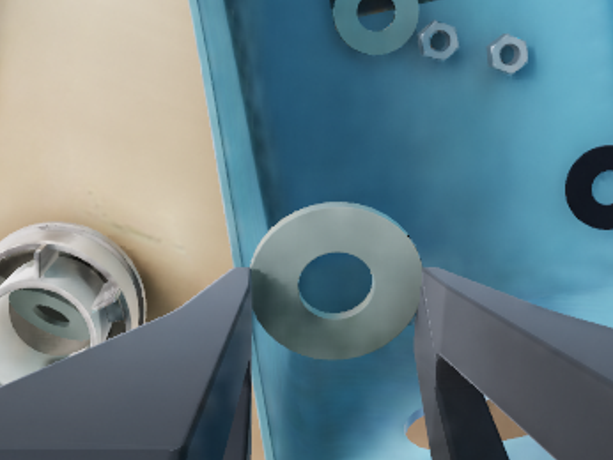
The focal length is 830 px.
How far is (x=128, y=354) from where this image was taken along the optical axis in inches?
2.75

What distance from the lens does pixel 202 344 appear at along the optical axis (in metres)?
0.074

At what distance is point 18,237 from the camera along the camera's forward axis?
0.228m

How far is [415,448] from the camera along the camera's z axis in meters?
0.189

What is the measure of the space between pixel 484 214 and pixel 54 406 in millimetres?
198

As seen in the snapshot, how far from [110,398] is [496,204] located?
197 millimetres

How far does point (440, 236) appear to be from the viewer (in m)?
0.242

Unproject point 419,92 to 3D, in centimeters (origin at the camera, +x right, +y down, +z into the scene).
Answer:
(3.1, -3.9, 23.3)

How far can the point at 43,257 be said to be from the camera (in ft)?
0.698

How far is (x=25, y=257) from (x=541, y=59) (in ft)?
0.508

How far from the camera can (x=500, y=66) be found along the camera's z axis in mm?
228

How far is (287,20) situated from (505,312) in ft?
0.502

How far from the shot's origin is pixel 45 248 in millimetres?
214

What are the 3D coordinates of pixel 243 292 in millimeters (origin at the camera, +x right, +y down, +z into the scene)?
(-8, 7, 100)
